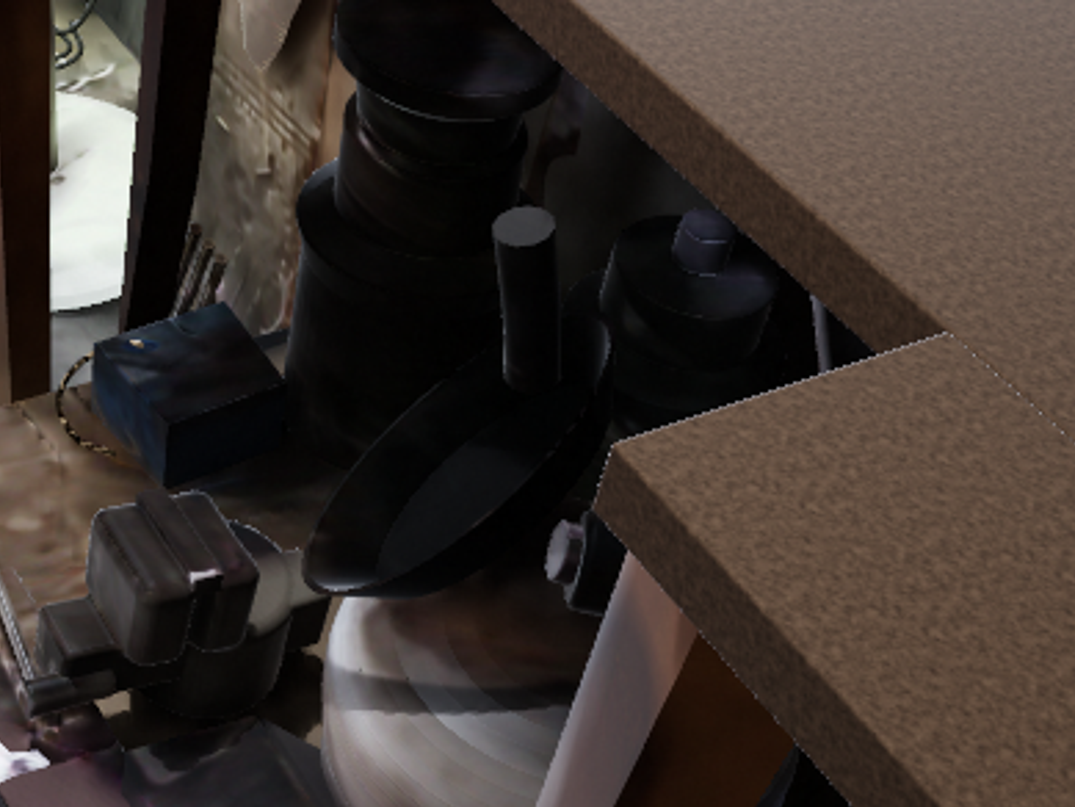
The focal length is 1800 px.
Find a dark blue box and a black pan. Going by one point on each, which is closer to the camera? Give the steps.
Dark blue box: at (189, 432), depth ≈ 141.5 cm
Black pan: at (382, 545), depth ≈ 115.8 cm
Compare the depths: 115.8 < 141.5
Closer: black pan
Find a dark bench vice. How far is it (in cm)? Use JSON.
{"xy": [147, 565], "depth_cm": 114.8}
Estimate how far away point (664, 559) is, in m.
0.646
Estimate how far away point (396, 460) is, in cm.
117.5
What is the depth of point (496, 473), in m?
1.125
